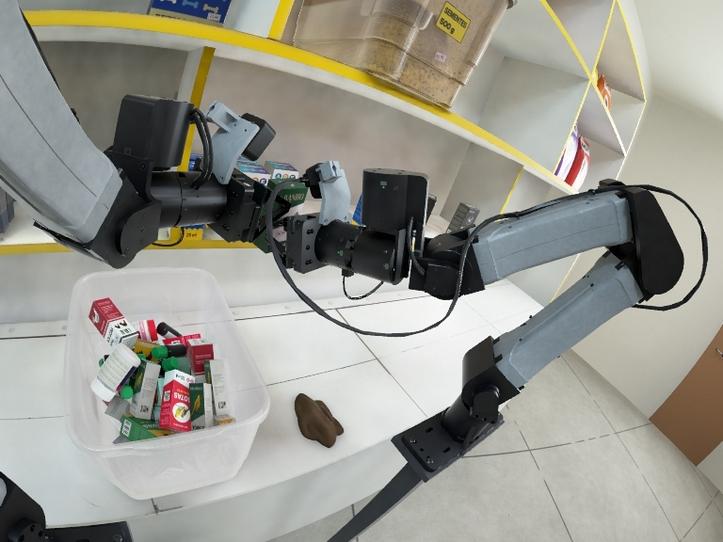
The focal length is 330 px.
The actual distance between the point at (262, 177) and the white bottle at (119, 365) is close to 38.5 cm.
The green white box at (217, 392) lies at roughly 47.3 cm from the camera.
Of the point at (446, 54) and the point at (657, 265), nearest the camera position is the point at (657, 265).
